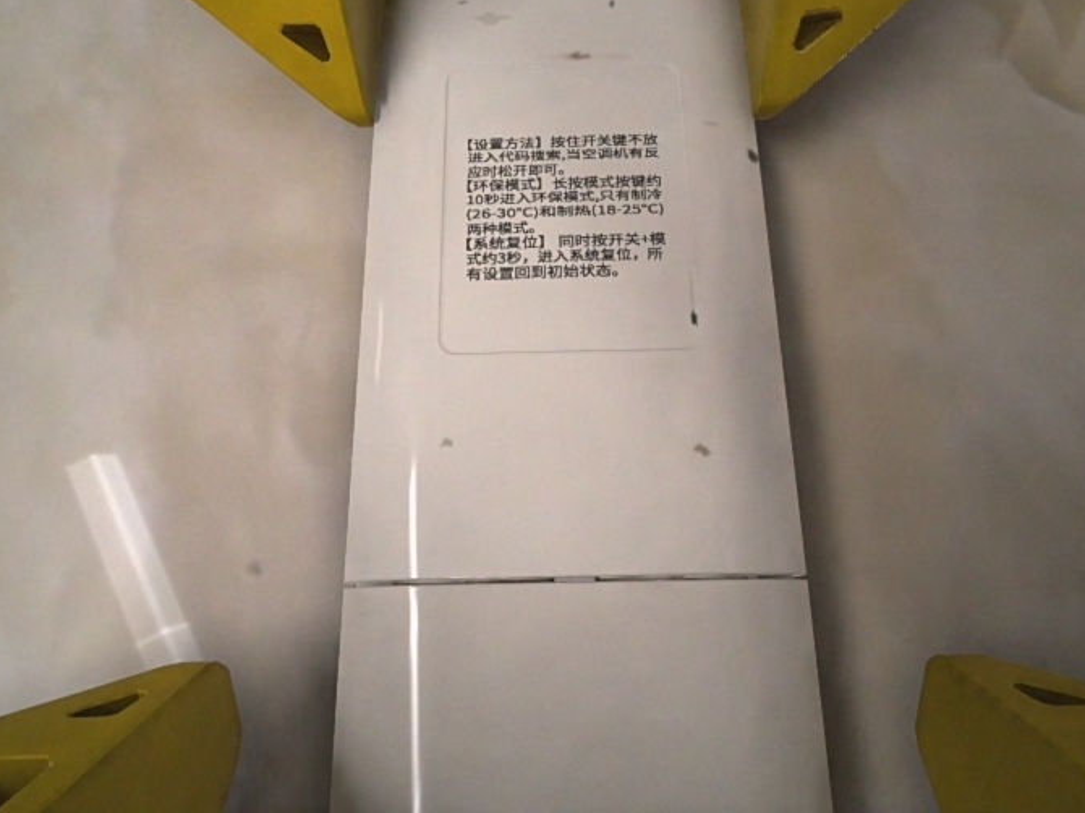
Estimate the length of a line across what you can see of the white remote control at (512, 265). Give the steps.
Actual size ≈ 5.3 cm
Opposite edges: (364, 268), (770, 262)
Size in pixels = √((770 − 364)² + (268 − 262)²) = 406 px
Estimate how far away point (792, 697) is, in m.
0.084
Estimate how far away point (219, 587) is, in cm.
10.6
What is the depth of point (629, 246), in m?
0.099
